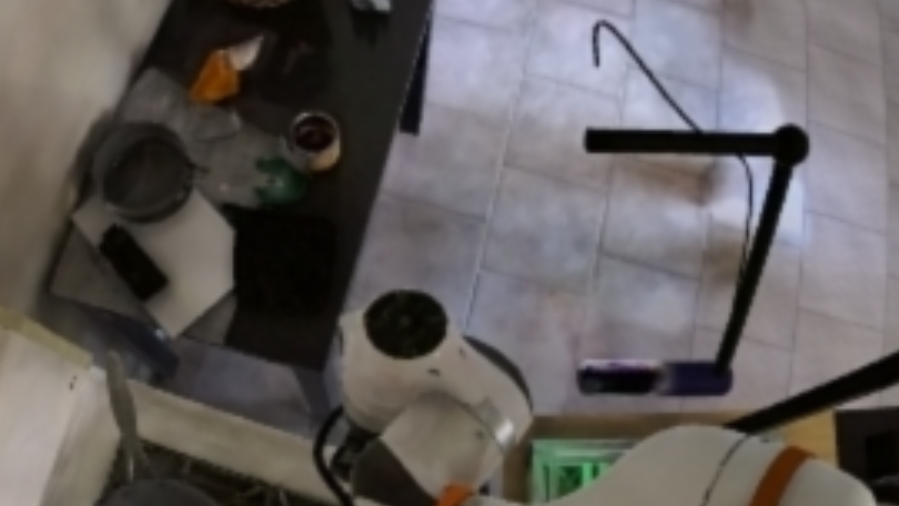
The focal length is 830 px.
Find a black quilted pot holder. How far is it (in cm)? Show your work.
Location: (291, 248)
Opposite edges: (233, 255), (332, 270)
Size in the image = sqrt((332 - 233)^2 + (270 - 255)^2) = 100 px
Physical size: about 16.5 cm
Distance from the camera = focal length * physical size / size in the image = 830 * 16.5 / 100 = 136.9 cm
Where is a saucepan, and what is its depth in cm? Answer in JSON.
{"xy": [141, 158], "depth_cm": 145.9}
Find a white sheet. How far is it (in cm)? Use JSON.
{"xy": [204, 244], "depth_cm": 139.4}
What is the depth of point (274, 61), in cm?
154.3
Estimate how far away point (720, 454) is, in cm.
50.4
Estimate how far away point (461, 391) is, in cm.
67.9
